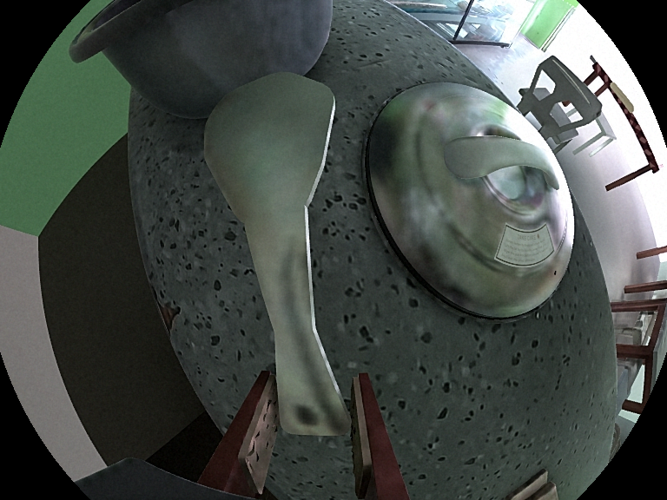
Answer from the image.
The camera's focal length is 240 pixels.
distance camera the silver rice cooker lid seen at (x=457, y=187)
(Unit: cm) Leave out the unit. 17.0
In terms of depth, which comes first from the camera: the spot at pixel (x=565, y=211) or the white rice paddle seen at (x=275, y=116)? white rice paddle seen at (x=275, y=116)
Say which is nearer to the lens: the spot at pixel (x=306, y=385) or the spot at pixel (x=402, y=197). spot at pixel (x=306, y=385)
So how far away from us is the spot at pixel (x=316, y=427) in this picture? (Unit: cm) Leave out the unit. 6.6
distance camera the spot at pixel (x=254, y=162)
(Unit: cm) Leave out the unit. 8.9
Compared with the spot at pixel (x=564, y=237), is the spot at pixel (x=265, y=232) closer to the camera? Yes
